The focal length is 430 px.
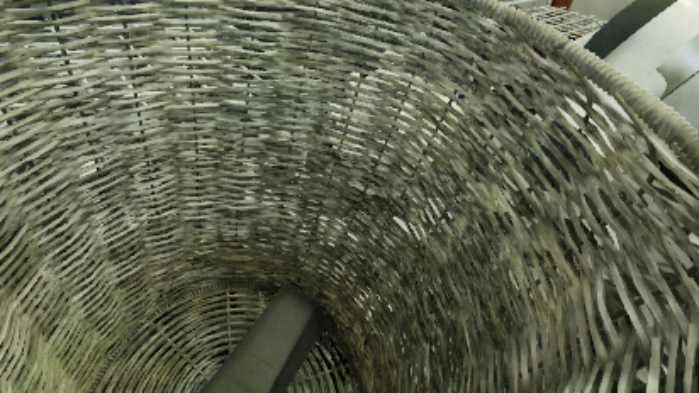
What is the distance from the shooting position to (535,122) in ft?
0.633

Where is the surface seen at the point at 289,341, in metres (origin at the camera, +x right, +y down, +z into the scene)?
(-0.044, 0.104, 0.308)

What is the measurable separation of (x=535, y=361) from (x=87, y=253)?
24.0 centimetres

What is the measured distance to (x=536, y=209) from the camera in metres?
0.187

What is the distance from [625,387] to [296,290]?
26.0cm

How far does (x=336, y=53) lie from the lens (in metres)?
0.251

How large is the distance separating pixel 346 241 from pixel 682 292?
1.535 ft

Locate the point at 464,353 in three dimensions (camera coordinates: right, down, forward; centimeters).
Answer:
(5.6, 7.7, 21.4)

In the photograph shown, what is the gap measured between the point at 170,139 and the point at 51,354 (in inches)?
5.41

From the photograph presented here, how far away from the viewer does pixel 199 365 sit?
30.9 centimetres

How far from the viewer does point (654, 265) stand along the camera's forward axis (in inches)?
5.03

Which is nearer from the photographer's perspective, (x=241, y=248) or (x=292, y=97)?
(x=292, y=97)

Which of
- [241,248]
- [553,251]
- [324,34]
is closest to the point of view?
[553,251]

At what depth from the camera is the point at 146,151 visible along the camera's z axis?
25.2cm

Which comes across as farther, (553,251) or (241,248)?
(241,248)

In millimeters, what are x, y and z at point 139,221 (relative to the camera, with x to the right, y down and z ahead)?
(-137, 16, 274)

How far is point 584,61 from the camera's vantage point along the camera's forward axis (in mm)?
174

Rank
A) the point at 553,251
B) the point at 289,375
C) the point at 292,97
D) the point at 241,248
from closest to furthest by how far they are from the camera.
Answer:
the point at 553,251, the point at 292,97, the point at 289,375, the point at 241,248

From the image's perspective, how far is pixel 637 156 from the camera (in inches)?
5.87

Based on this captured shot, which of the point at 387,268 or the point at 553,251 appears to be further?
the point at 387,268

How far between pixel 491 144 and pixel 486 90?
0.028 meters

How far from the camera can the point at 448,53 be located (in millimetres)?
222

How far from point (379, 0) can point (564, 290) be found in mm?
171
